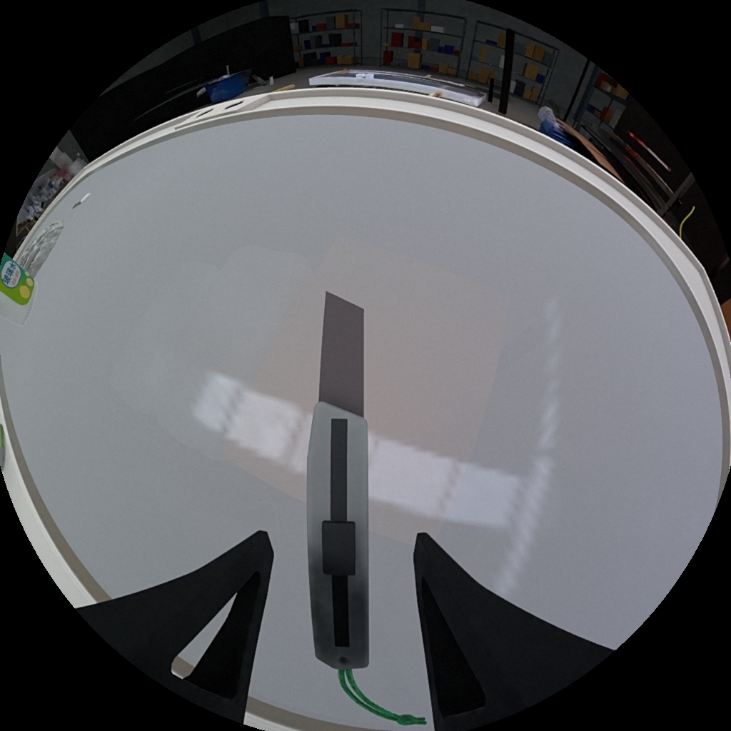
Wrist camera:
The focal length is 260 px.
<question>Is it pixel (x=429, y=629) or pixel (x=330, y=403) that's farther from the camera?</question>
<answer>Pixel (x=330, y=403)</answer>
<question>Is it pixel (x=421, y=555) or pixel (x=360, y=479) that's farther from the camera?</question>
<answer>Pixel (x=360, y=479)</answer>
<question>Is it pixel (x=588, y=188) or pixel (x=336, y=624) that's farther from the camera?</question>
<answer>Pixel (x=588, y=188)</answer>
